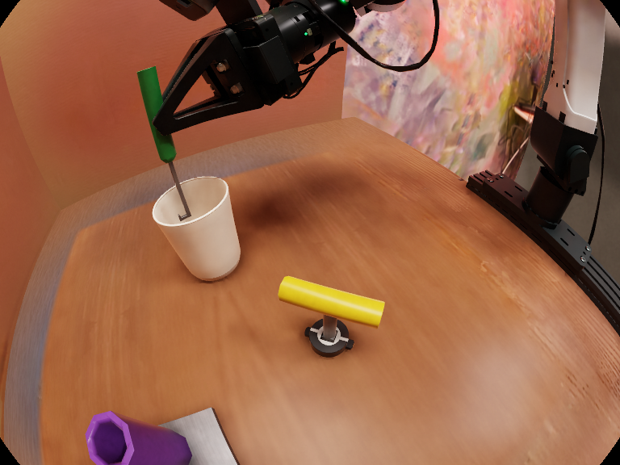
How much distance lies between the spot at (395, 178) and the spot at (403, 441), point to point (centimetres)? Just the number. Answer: 34.4
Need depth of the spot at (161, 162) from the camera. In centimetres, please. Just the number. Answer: 46.3
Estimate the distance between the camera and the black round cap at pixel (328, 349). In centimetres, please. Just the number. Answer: 17.9
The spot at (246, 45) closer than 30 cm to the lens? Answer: yes
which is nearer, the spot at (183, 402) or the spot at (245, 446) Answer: spot at (245, 446)
